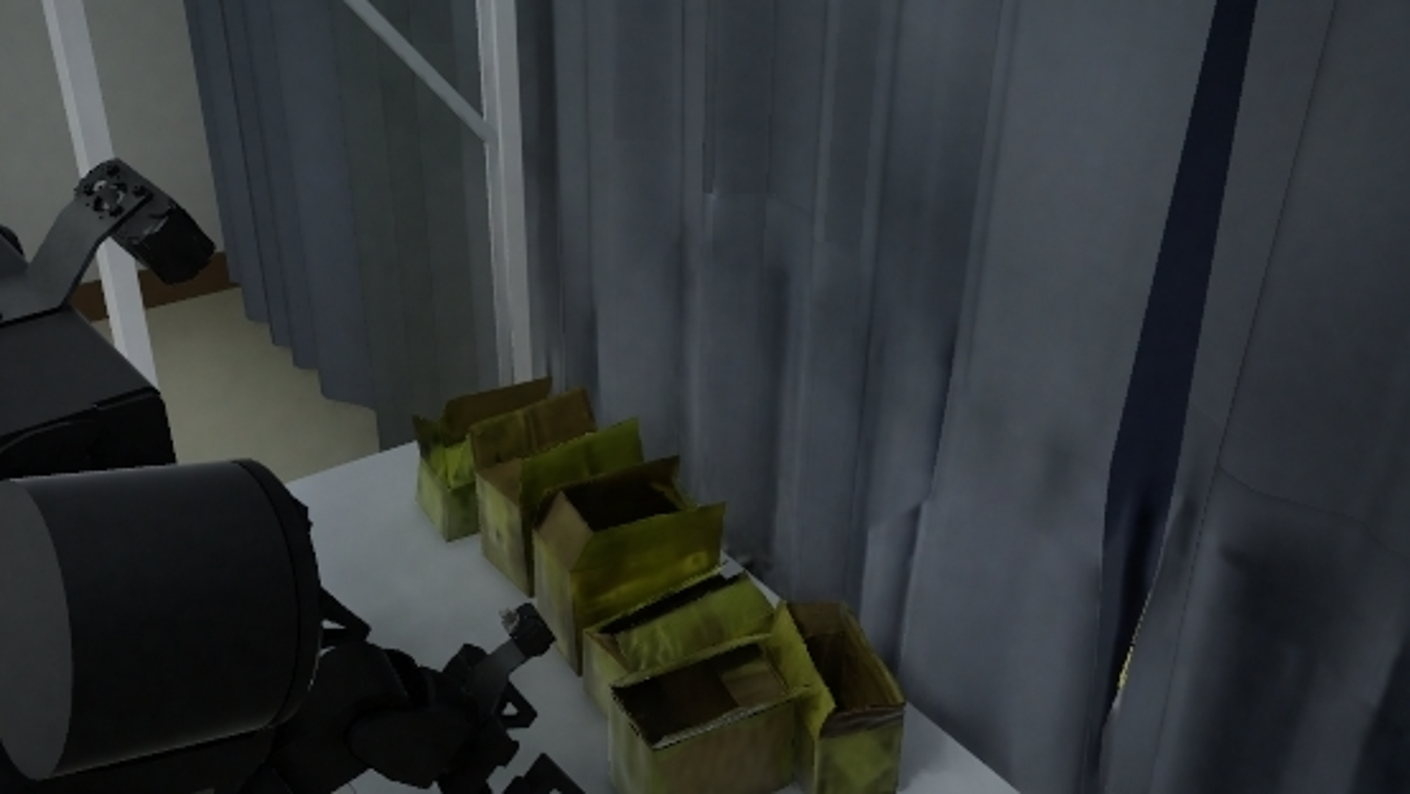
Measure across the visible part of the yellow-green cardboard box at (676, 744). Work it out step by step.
Physical size ≈ 17.2 cm
Edges: (611, 767), (793, 706)
Apparent size = √((793 - 611)² + (767 - 706)²) = 192 px
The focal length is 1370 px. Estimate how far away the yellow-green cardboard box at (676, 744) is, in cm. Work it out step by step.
Depth = focal length × physical size / apparent size = 1370 × 17.2 / 192 = 122.7 cm
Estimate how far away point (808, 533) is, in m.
1.463
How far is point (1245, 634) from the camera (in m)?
0.987
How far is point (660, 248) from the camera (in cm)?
160.9
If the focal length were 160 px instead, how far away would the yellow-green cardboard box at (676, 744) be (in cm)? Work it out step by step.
Depth = focal length × physical size / apparent size = 160 × 17.2 / 192 = 14.3 cm
